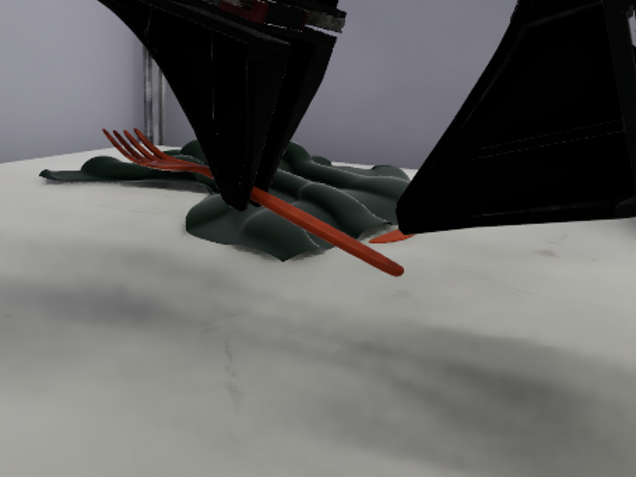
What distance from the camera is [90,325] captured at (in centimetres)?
23.1

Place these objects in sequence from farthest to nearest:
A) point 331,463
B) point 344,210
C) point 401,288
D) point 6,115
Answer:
point 6,115 → point 344,210 → point 401,288 → point 331,463

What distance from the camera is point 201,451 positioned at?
158mm

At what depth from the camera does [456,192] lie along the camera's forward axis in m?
0.175

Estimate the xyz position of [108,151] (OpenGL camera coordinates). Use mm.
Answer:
(-314, 130, -762)

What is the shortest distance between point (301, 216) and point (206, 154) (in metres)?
0.054

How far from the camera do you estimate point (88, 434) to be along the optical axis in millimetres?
162

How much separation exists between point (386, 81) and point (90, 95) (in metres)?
0.475

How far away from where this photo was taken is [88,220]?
0.395 metres

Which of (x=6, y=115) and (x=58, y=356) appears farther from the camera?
(x=6, y=115)

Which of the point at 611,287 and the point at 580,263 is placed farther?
the point at 580,263

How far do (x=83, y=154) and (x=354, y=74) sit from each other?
44.4 centimetres

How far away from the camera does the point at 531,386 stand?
0.675 feet

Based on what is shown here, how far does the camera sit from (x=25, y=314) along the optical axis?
0.237 metres

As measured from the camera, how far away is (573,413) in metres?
0.190

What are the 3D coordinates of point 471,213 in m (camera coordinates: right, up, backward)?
(0.051, 0.009, -0.174)

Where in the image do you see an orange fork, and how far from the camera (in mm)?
[385,266], 212 mm

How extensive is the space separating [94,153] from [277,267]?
0.538m
